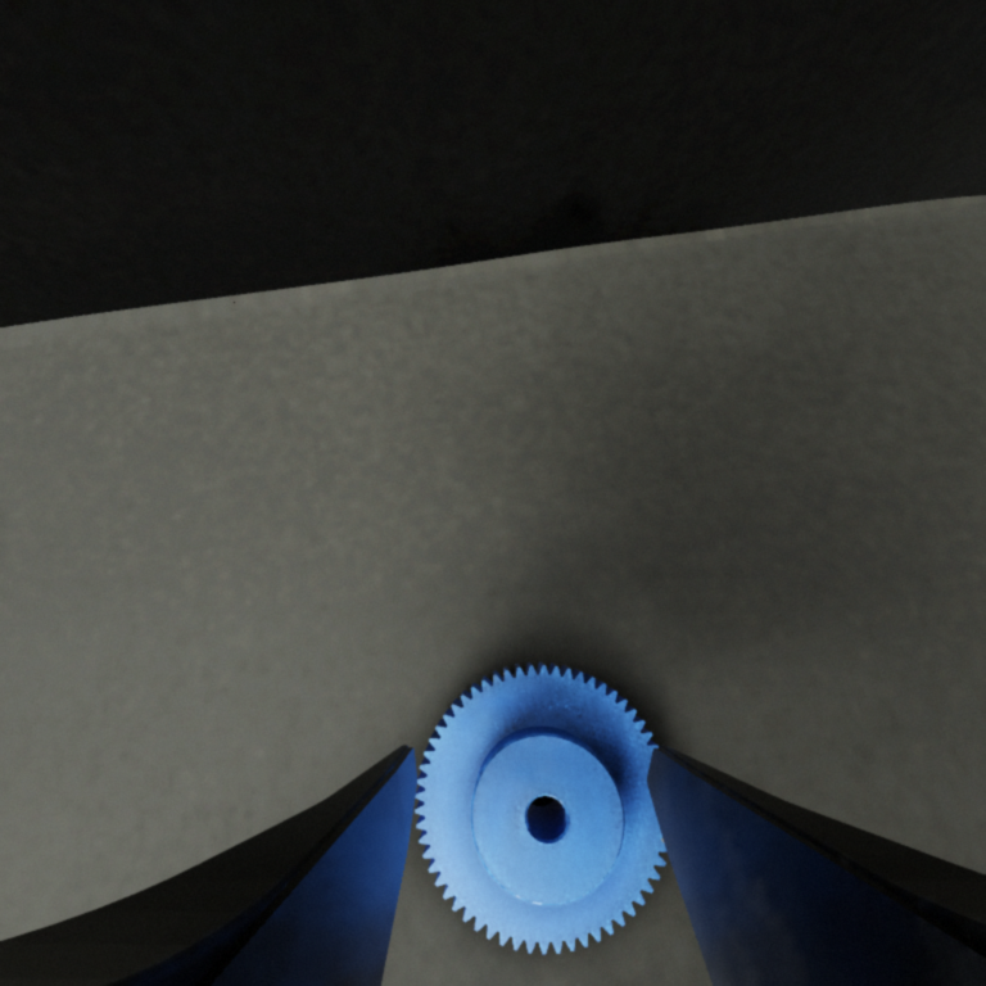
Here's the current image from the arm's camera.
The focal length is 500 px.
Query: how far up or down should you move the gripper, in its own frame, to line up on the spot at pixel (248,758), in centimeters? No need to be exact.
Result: The TCP, moving up or down in gripper coordinates to center on the spot at pixel (248,758), needs to go 2 cm down.
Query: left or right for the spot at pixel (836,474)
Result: The lateral correction needed for the spot at pixel (836,474) is to the right.
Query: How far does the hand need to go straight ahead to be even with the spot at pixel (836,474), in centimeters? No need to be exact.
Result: To be level with the spot at pixel (836,474), the gripper must still advance 7 cm.
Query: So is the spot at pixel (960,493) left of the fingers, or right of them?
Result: To line up with the spot at pixel (960,493), the gripper must shift right.
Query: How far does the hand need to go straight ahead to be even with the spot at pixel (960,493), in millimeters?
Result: The fingertips would come level with the spot at pixel (960,493) after a forward move of 64 mm.
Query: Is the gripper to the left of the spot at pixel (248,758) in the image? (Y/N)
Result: N.
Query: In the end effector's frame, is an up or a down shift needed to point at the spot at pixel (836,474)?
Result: For pointing at the spot at pixel (836,474), the required vertical shift in the end effector's frame is up.
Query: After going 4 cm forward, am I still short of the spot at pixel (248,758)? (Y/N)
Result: N.
